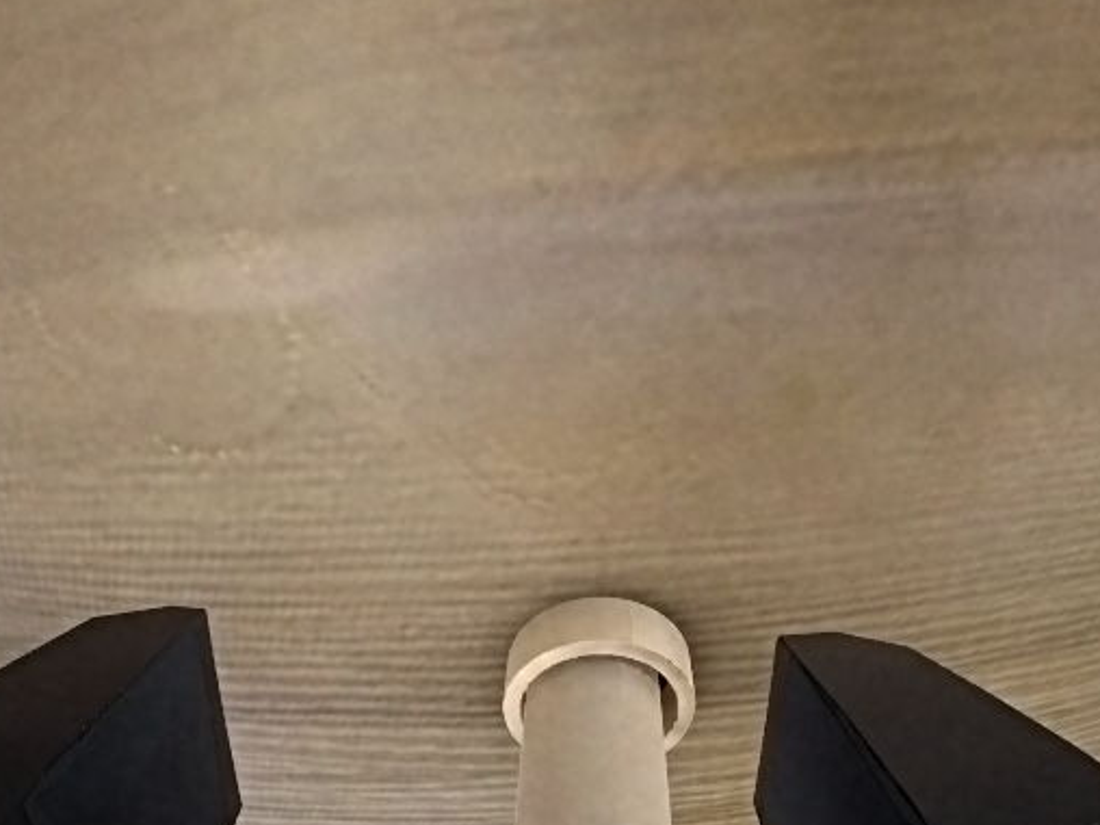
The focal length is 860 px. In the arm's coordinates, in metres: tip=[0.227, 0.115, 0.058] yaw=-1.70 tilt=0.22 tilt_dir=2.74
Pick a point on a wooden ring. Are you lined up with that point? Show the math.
Wooden ring: pixel (555, 642)
Spot straight below the gripper: (540, 362)
Offset right in the image ≈ 0.004 m
Offset up in the image ≈ -0.058 m
Image right, in the arm's axes = (cos(yaw), sin(yaw)) = (cos(-1.70), sin(-1.70)) = (-0.129, -0.992)
Image up, in the arm's axes = (-sin(yaw), cos(yaw)) = (0.992, -0.129)
Move = offset right * image right + offset up * image up = 0.004 * (-0.129, -0.992) + (-0.058) * (0.992, -0.129) = (-0.058, 0.004) m
New position = tip + move = (0.227, 0.115) + (-0.058, 0.004) = (0.169, 0.119) m
Distance to move = sqrt((-0.058)^2 + 0.004^2) = 0.058 m
Lined up (within 0.02 m)? 0.058 >= 0.02, so no
